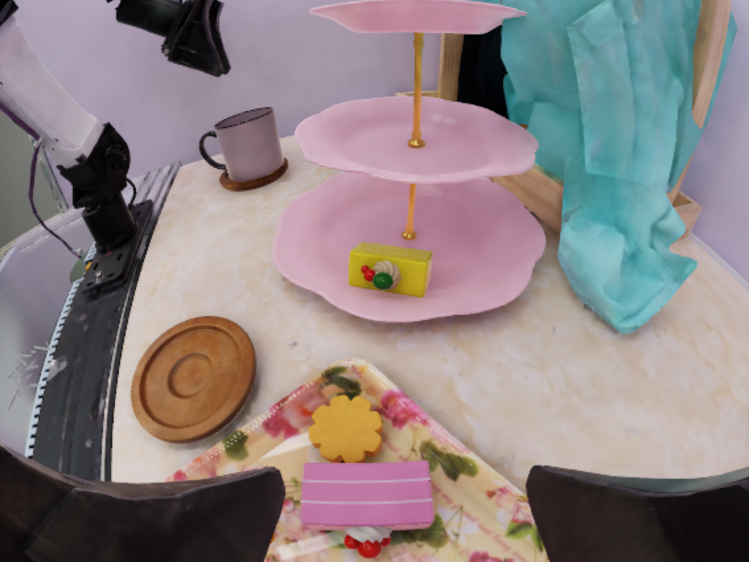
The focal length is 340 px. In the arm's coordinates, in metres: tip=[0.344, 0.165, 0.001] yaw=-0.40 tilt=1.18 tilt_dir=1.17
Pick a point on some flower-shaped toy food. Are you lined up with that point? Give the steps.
Flower-shaped toy food: at (359, 437)
Going straight down, the gripper lands at: (403, 501)
Offset right in the image ≈ -0.026 m
Offset up in the image ≈ 0.042 m
Image right, in the arm's axes = (cos(yaw), sin(yaw)) = (cos(-0.40), sin(-0.40)) = (0.921, -0.389)
Image up, in the arm's axes = (-sin(yaw), cos(yaw)) = (0.389, 0.921)
Move = offset right × image right + offset up × image up = -0.026 × (0.921, -0.389) + 0.042 × (0.389, 0.921) = (-0.008, 0.049) m
New position = tip + move = (0.344, 0.165) + (-0.008, 0.049) = (0.336, 0.214) m
Length of the move = √((-0.008)² + 0.049²) = 0.050 m
Lined up (within 0.02 m)? 0.050 ≥ 0.02, so no
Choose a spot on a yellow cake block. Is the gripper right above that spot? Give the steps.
Yellow cake block: at (367, 271)
Going straight down, the gripper lands at: (403, 501)
Offset right in the image ≈ -0.026 m
Offset up in the image ≈ 0.161 m
Image right, in the arm's axes = (cos(yaw), sin(yaw)) = (cos(-0.40), sin(-0.40)) = (0.921, -0.389)
Image up, in the arm's axes = (-sin(yaw), cos(yaw)) = (0.389, 0.921)
Move = offset right × image right + offset up × image up = -0.026 × (0.921, -0.389) + 0.161 × (0.389, 0.921) = (0.039, 0.158) m
New position = tip + move = (0.344, 0.165) + (0.039, 0.158) = (0.383, 0.323) m
Length of the move = √(0.039² + 0.158²) = 0.163 m
Lined up (within 0.02 m)? 0.163 ≥ 0.02, so no
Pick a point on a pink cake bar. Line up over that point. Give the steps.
Pink cake bar: at (330, 496)
Going straight down, the gripper lands at: (403, 501)
Offset right in the image ≈ -0.035 m
Offset up in the image ≈ 0.001 m
Image right, in the arm's axes = (cos(yaw), sin(yaw)) = (cos(-0.40), sin(-0.40)) = (0.921, -0.389)
Image up, in the arm's axes = (-sin(yaw), cos(yaw)) = (0.389, 0.921)
Move = offset right × image right + offset up × image up = -0.035 × (0.921, -0.389) + 0.001 × (0.389, 0.921) = (-0.032, 0.015) m
New position = tip + move = (0.344, 0.165) + (-0.032, 0.015) = (0.312, 0.180) m
Length of the move = √((-0.032)² + 0.015²) = 0.035 m
Lined up to begin with (within 0.02 m)? 0.035 ≥ 0.02, so no
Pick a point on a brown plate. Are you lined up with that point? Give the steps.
Brown plate: at (202, 353)
Going straight down, the gripper lands at: (403, 501)
Offset right in the image ≈ -0.154 m
Offset up in the image ≈ 0.100 m
Image right, in the arm's axes = (cos(yaw), sin(yaw)) = (cos(-0.40), sin(-0.40)) = (0.921, -0.389)
Image up, in the arm's axes = (-sin(yaw), cos(yaw)) = (0.389, 0.921)
Move = offset right × image right + offset up × image up = -0.154 × (0.921, -0.389) + 0.100 × (0.389, 0.921) = (-0.103, 0.152) m
New position = tip + move = (0.344, 0.165) + (-0.103, 0.152) = (0.241, 0.317) m
Length of the move = √((-0.103)² + 0.152²) = 0.184 m
Lined up (within 0.02 m)? 0.184 ≥ 0.02, so no
